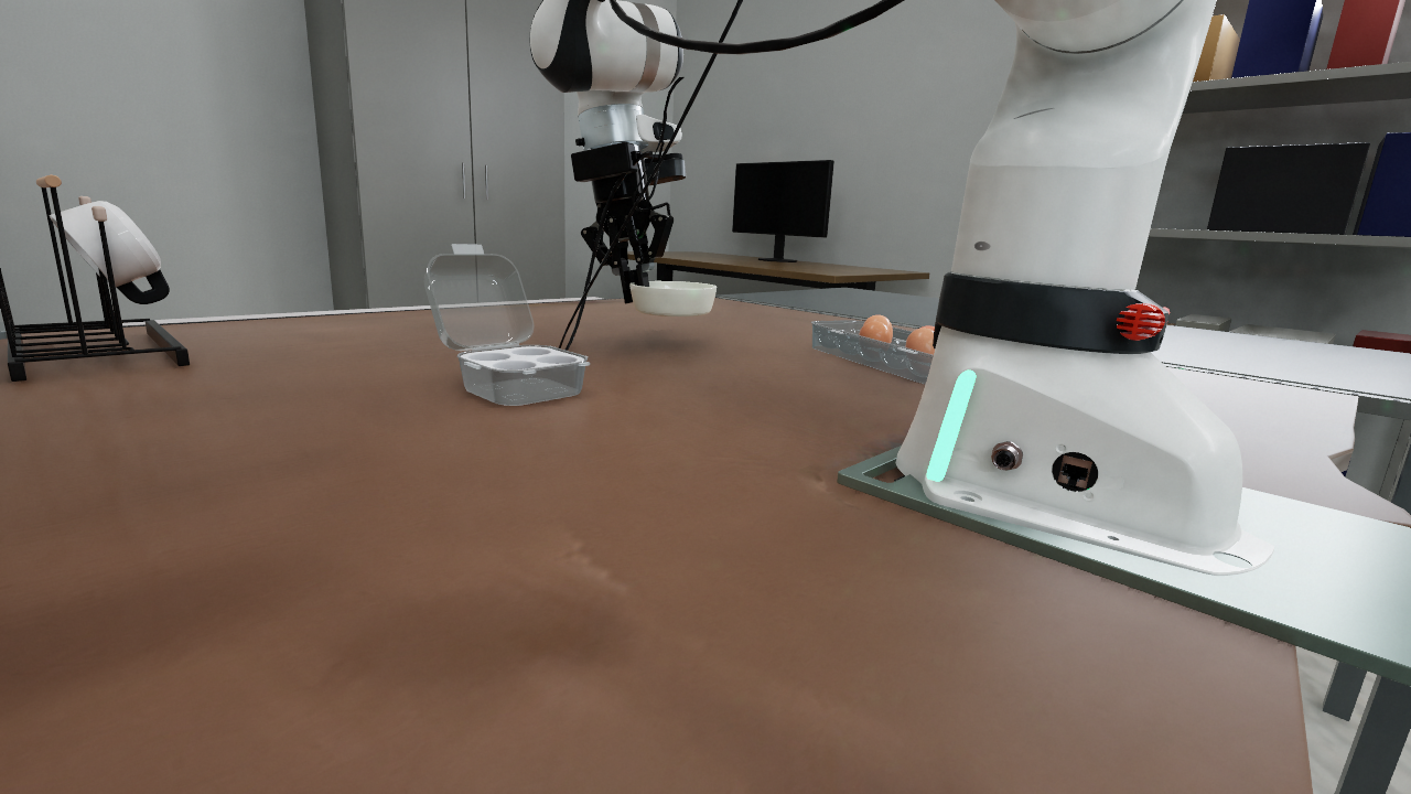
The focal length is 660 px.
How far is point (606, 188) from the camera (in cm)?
86.3
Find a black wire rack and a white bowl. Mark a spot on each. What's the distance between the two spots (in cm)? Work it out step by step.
Black wire rack: pixel (18, 375), depth ≈ 59.2 cm
White bowl: pixel (675, 301), depth ≈ 85.2 cm
Offset across the image ≈ 59.1 cm
Depth offset = 85.2 - 59.2 = 26.0 cm
Distance = √(offset across the image² + depth offset²) = √(59.1² + 26.0²) = 64.6 cm
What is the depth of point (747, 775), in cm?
20.8
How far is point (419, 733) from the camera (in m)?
0.218
